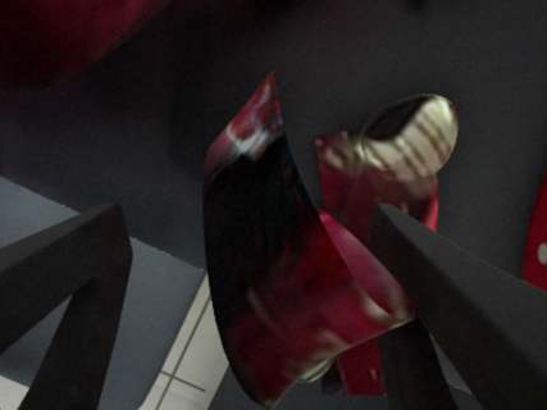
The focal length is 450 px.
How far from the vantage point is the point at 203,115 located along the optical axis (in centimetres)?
12.9

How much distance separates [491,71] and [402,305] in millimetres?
92

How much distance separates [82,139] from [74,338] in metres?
0.072

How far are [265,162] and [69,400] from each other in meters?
0.050

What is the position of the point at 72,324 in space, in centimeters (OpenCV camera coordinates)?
(-3.5, 2.1, 7.9)

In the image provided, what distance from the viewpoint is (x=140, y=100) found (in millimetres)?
129

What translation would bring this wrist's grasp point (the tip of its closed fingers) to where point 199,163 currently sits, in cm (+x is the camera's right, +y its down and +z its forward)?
(-1.7, -1.7, 3.9)

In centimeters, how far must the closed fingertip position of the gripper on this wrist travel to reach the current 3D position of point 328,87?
5.5

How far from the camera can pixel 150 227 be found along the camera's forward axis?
0.135m

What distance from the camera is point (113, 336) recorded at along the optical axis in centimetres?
8.5

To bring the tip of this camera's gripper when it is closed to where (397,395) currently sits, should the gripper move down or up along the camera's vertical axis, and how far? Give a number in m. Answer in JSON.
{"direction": "down", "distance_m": 0.026}

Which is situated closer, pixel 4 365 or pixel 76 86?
pixel 76 86

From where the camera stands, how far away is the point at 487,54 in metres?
0.124

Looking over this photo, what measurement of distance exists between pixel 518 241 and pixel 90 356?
0.387 ft

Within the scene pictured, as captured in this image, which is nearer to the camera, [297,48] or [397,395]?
[397,395]

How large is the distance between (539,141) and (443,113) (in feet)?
0.124

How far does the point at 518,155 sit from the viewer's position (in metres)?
0.127

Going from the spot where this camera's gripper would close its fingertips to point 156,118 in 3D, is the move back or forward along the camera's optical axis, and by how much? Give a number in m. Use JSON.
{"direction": "forward", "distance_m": 0.038}

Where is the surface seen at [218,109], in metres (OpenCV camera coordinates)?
(-0.016, -0.027, 0.129)

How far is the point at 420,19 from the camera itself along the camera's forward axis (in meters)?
0.123

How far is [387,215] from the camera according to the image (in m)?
0.077

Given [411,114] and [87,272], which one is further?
[411,114]

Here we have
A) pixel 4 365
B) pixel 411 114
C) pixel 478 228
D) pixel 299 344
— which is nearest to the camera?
pixel 299 344

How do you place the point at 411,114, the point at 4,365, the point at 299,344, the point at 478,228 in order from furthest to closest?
the point at 4,365
the point at 478,228
the point at 411,114
the point at 299,344

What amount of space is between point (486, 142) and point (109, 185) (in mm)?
110

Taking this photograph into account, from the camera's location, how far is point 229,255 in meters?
0.074

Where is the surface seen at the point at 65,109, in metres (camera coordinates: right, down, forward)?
(-0.060, -0.027, 0.130)
